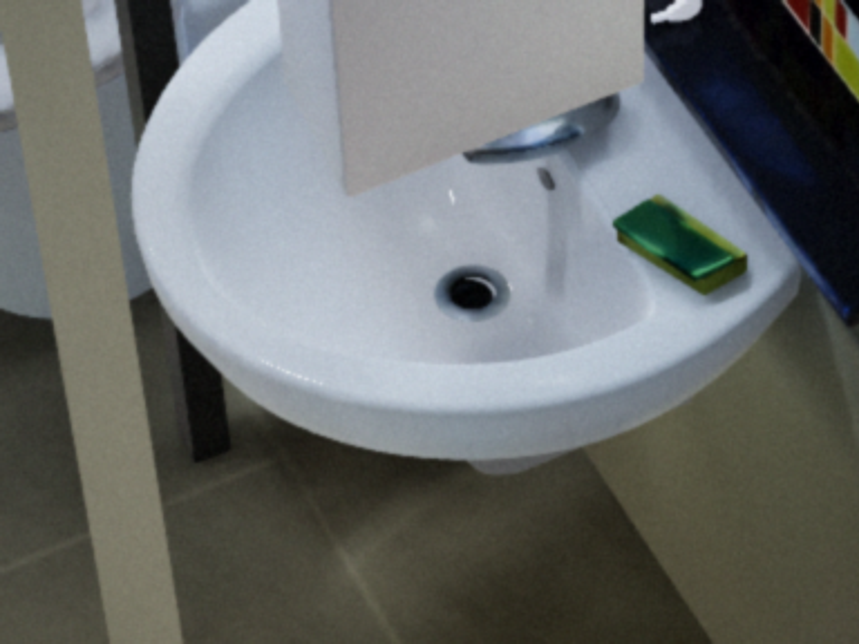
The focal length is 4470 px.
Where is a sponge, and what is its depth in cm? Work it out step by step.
Location: (696, 260)
Edges: (628, 211), (731, 279)
Apparent size = √((731 − 628)² + (279 − 211)²) = 123 px
Actual size ≈ 10.8 cm
Depth = focal length × actual size / apparent size = 4470 × 10.8 / 123 = 392.5 cm
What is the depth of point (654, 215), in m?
3.840
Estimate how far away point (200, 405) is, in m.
4.635
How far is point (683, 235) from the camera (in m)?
3.824
